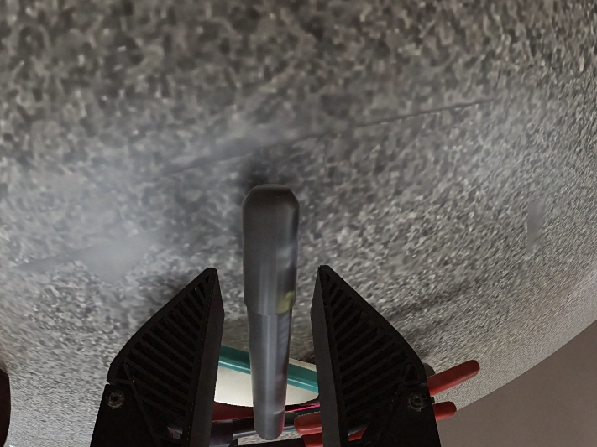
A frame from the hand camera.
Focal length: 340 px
Horizontally, the surface at x=432, y=370 is offset from the gripper to the right.
Centering the tool tip on the surface at x=251, y=197 calls for a sideways translation of 0.004 meters left.
The distance from the fingertips to the surface at x=275, y=189 is 0.036 meters.
